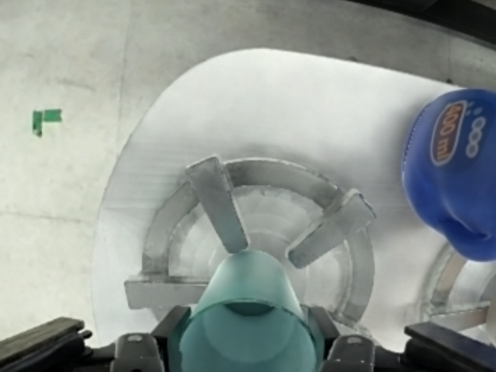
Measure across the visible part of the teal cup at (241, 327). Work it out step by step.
Physical size ≈ 4.1 cm
Opposite edges: (183, 327), (308, 327)
Size in pixels = 308 - 183 = 125 px
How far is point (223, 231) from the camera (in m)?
0.18
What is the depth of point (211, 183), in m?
0.17
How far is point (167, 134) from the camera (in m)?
0.19
